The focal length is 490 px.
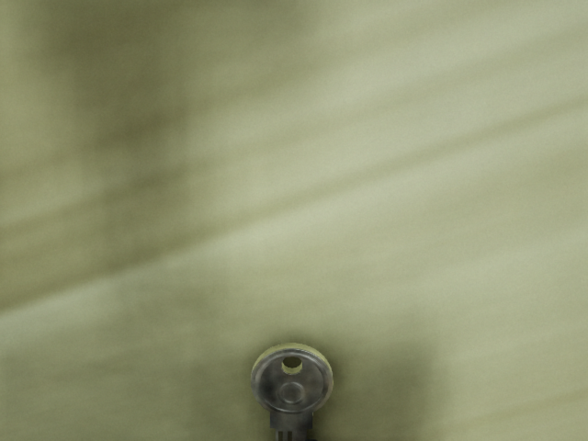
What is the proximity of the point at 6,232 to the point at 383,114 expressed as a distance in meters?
0.070

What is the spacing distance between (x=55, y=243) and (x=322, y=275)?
0.049 m

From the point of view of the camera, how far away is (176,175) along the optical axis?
8.5 cm

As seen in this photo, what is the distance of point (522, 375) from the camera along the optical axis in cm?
9.8

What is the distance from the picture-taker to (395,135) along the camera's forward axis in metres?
0.083

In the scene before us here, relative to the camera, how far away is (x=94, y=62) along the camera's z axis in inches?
3.11

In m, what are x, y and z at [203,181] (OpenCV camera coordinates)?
(-0.016, -0.007, 0.085)

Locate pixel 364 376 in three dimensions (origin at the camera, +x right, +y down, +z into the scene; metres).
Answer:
(0.014, 0.031, 0.098)

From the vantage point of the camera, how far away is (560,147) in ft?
0.275

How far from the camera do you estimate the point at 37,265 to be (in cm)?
9.0

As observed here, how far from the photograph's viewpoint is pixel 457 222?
88 mm

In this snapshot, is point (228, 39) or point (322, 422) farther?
point (322, 422)

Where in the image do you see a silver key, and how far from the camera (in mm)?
[301,386], 95 mm

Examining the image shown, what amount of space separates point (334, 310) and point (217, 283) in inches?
0.90

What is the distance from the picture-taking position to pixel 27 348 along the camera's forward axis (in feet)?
0.315

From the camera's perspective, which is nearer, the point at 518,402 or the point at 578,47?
the point at 578,47

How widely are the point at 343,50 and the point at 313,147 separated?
0.016m
